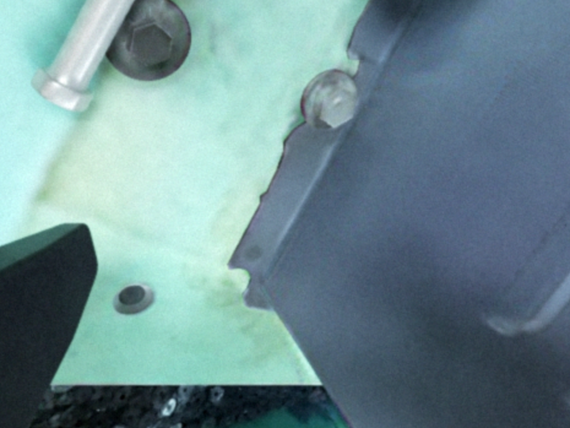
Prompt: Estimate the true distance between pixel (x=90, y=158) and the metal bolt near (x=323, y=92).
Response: ~98 mm

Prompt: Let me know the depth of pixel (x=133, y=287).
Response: ~257 mm

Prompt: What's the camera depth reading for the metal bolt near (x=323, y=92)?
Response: ~212 mm

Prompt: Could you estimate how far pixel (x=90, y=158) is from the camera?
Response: ~194 mm

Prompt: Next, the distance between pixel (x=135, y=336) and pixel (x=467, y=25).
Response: ~208 mm

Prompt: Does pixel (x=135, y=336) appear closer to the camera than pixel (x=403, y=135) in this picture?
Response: no

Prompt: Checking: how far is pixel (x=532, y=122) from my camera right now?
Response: ~165 mm

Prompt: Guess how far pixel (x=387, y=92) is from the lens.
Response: ~219 mm

